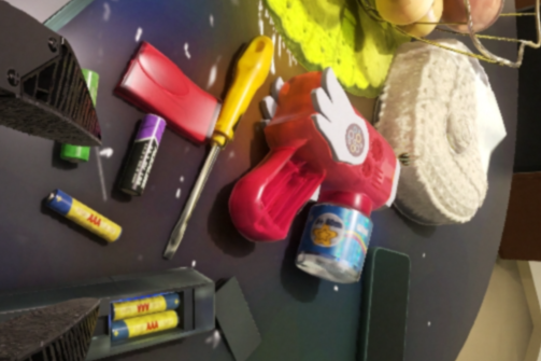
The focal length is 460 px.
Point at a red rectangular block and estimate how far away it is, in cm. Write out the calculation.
Location: (190, 115)
Opposite edges: (129, 66), (216, 121)
Size in pixels = √((216 − 129)² + (121 − 66)²) = 103 px
Real size ≈ 6.9 cm
Distance from the camera = focal length × real size ÷ size in pixels = 460 × 6.9 ÷ 103 = 30.8 cm
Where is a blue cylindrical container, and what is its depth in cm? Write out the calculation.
Location: (333, 258)
Opposite edges: (303, 233), (366, 250)
Size in pixels = √((366 − 303)² + (250 − 233)²) = 65 px
Real size ≈ 5.2 cm
Distance from the camera = focal length × real size ÷ size in pixels = 460 × 5.2 ÷ 65 = 36.8 cm
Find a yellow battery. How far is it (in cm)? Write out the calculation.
Location: (65, 200)
Opposite edges: (48, 195), (119, 237)
Size in pixels = √((119 − 48)² + (237 − 195)²) = 82 px
Real size ≈ 4.5 cm
Distance from the camera = focal length × real size ÷ size in pixels = 460 × 4.5 ÷ 82 = 25.2 cm
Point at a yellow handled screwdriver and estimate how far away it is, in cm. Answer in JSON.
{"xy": [254, 66], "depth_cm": 32.8}
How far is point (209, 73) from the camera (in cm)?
32.7
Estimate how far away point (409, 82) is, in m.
0.472
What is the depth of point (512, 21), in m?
0.837
